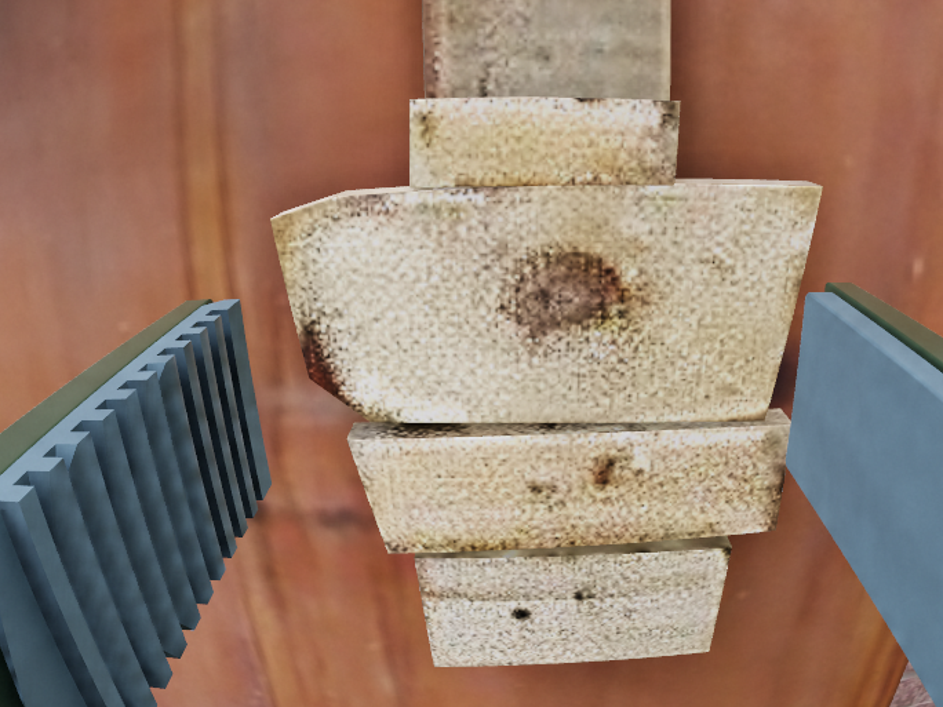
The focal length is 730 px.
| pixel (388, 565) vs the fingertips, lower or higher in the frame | Lower. |
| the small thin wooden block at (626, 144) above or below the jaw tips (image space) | Above. |
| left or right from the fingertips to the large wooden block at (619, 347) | Right. |
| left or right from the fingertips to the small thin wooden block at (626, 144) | Right. |
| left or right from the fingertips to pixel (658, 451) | Right. |
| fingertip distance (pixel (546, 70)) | 3 inches. |
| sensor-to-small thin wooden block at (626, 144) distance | 5 inches. |
